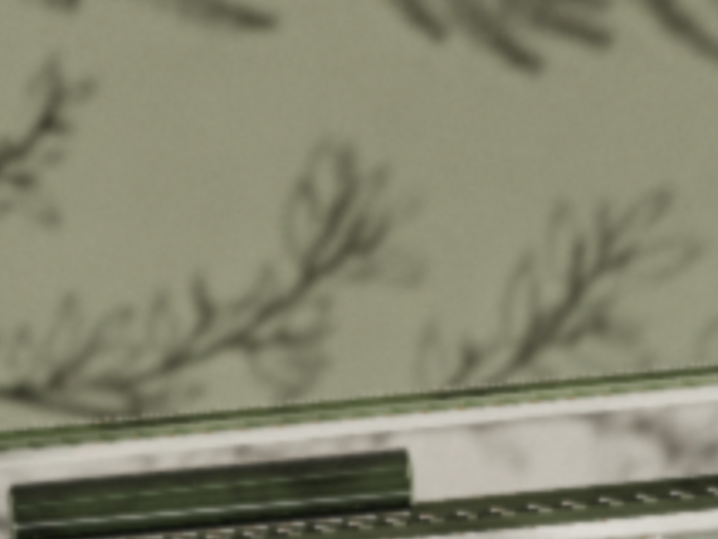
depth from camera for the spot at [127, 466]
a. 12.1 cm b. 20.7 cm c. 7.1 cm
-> b.
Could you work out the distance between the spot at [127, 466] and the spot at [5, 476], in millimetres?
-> 11 mm
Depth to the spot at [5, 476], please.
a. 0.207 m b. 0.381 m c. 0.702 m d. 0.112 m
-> a.
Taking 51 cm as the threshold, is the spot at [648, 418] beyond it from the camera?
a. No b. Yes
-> a.
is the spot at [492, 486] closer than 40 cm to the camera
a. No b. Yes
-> b.
